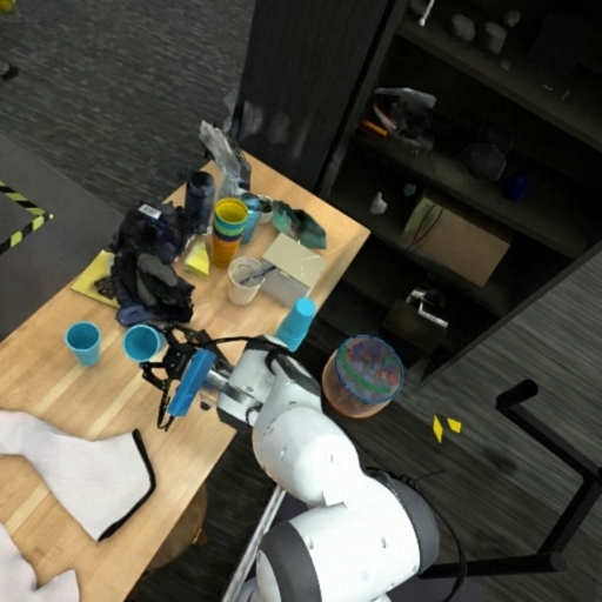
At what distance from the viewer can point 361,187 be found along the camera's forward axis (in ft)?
7.07

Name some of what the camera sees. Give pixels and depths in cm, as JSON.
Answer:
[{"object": "white cloth", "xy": [105, 474], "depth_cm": 106.1}, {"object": "whitish plastic cup", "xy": [247, 272], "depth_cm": 138.2}, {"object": "light blue cup", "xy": [134, 346], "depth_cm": 102.3}, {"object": "dark flask", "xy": [194, 199], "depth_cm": 136.5}]

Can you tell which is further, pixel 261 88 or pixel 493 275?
pixel 493 275

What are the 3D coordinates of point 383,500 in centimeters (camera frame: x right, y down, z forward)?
(9.6, 23.1, 55.3)

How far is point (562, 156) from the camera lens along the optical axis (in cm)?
186.8

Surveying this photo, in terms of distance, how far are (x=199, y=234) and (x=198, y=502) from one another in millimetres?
785

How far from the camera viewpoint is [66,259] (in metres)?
2.45

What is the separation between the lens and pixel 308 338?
8.545ft

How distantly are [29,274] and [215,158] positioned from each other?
148.5 cm

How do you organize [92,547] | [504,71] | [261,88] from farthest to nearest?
[261,88] > [504,71] > [92,547]

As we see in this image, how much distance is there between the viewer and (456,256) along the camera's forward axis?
78.11 inches

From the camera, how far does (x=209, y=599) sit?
1.86 m

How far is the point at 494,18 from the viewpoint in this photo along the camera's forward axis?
1650 mm

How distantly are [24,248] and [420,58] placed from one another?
81.25 inches

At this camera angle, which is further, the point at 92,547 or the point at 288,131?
the point at 288,131

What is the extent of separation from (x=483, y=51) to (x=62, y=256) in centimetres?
210.6

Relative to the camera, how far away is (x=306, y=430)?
23.14 inches

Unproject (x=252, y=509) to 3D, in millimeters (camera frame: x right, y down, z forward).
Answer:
(-212, 905, 2073)
